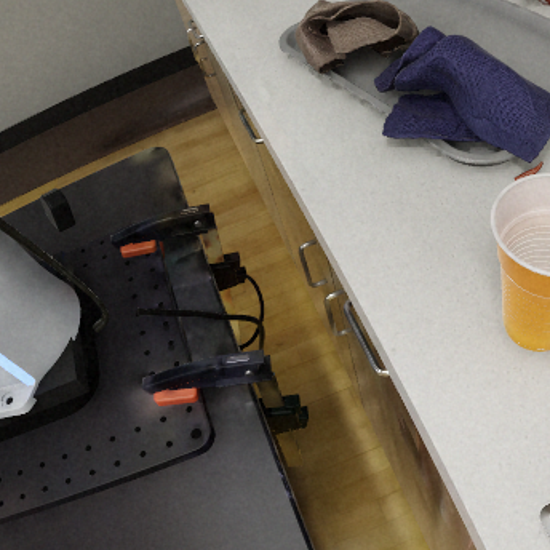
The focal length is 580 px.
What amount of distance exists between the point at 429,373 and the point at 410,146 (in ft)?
0.88

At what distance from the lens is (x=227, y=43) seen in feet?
2.74

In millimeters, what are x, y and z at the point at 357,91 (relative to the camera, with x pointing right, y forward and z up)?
(96, 649, 212)

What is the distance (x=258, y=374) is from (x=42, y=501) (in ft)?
0.75

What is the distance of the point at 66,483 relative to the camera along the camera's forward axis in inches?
18.64

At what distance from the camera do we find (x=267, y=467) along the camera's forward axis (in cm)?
45.9

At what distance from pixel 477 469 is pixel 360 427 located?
952 millimetres

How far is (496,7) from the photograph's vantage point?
0.73m

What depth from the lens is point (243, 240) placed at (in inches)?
69.29

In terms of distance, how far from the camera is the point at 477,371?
0.42 metres

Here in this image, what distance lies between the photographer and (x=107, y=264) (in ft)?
2.08

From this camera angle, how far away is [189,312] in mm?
532

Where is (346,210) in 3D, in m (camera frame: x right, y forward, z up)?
(0.069, 0.560, 0.063)
